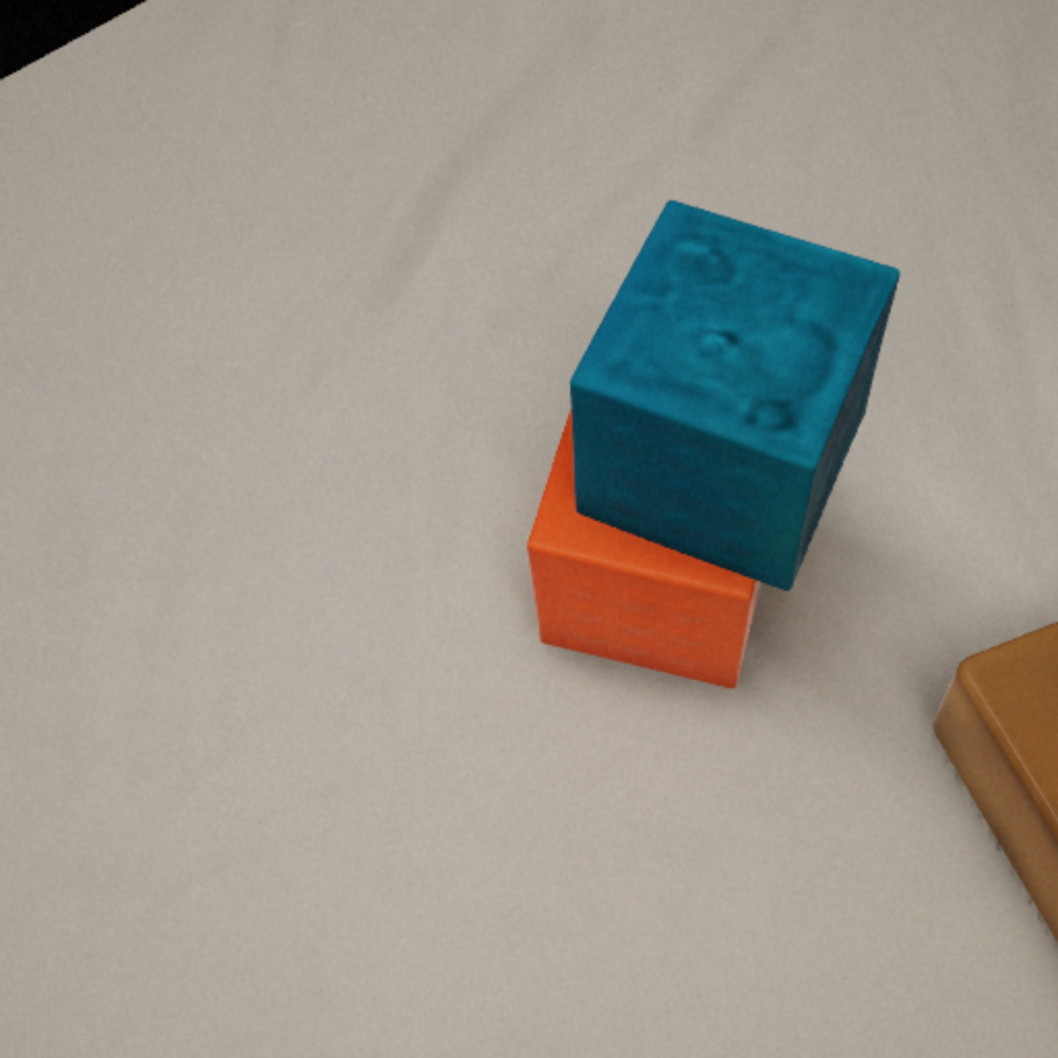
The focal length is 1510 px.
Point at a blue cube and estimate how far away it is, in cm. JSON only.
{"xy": [773, 335], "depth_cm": 31.2}
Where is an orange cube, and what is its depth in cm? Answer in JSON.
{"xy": [614, 581], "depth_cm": 35.6}
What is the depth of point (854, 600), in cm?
40.2
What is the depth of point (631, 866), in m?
0.371
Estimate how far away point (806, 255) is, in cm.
32.2
